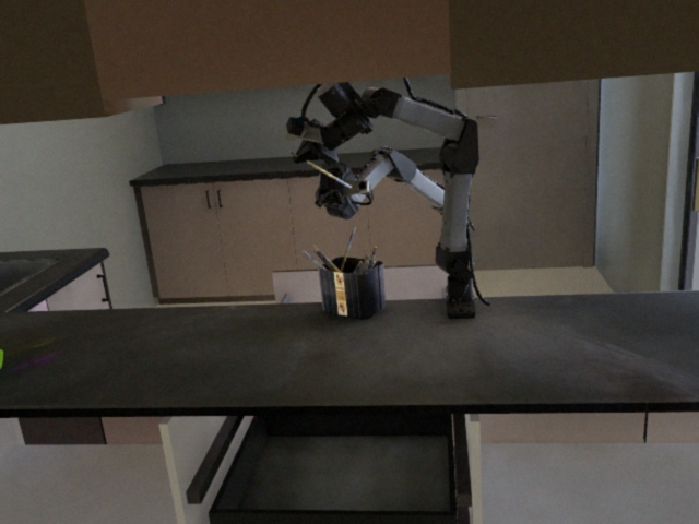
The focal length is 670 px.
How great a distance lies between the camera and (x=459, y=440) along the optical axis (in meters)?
1.554

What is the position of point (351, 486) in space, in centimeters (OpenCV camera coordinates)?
(0.4, 56.8, 169.8)

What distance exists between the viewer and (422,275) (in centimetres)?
222.6

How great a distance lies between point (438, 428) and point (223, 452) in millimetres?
610

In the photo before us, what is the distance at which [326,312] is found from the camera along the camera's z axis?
1761 mm

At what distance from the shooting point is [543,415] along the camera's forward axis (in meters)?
1.843

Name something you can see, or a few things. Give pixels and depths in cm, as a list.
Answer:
- dark grey chopstick container (364, 290): 167.2 cm

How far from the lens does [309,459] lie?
1.825 meters

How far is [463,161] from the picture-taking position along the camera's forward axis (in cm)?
158.8

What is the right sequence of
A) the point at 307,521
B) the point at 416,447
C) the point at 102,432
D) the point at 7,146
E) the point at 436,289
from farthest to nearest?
the point at 7,146
the point at 436,289
the point at 102,432
the point at 416,447
the point at 307,521

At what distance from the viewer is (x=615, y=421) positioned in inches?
71.88

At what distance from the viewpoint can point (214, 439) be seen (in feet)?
5.387

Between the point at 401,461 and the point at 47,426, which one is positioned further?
the point at 47,426

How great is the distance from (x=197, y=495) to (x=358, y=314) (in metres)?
0.568

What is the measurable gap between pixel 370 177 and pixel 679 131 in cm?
157.1

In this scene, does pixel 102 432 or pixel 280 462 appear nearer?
pixel 280 462

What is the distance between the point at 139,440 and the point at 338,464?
646 mm

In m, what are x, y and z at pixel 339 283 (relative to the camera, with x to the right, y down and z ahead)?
(-0.026, 0.054, 1.699)
